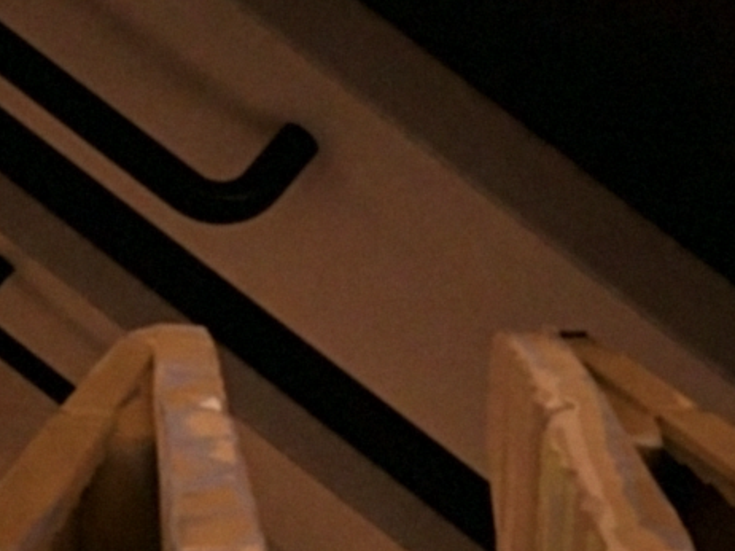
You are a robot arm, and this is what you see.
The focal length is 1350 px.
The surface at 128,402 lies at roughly 14.8 cm from the camera.
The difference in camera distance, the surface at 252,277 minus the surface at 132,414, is 22.2 cm.
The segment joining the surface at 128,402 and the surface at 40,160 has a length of 49.4 cm.
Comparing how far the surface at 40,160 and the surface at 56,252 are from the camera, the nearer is the surface at 56,252.
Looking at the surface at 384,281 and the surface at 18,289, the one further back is the surface at 18,289.
